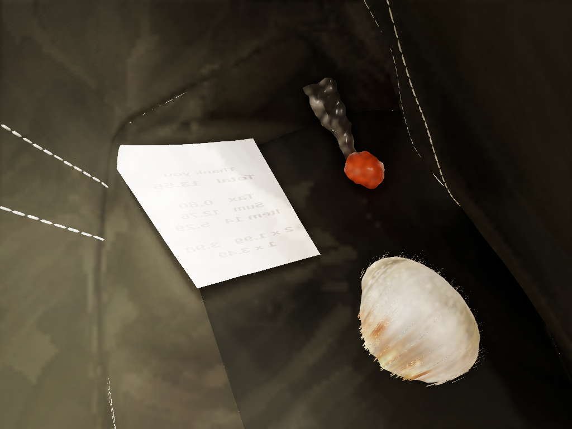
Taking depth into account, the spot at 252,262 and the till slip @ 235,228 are 1.8 centimetres apart.
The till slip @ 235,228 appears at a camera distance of 29.8 centimetres.
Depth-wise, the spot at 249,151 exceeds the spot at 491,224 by 11.3 centimetres.
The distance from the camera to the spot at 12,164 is 24.6 centimetres.
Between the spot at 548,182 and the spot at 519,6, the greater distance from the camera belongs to the spot at 548,182.
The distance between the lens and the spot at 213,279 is 28.4 centimetres.
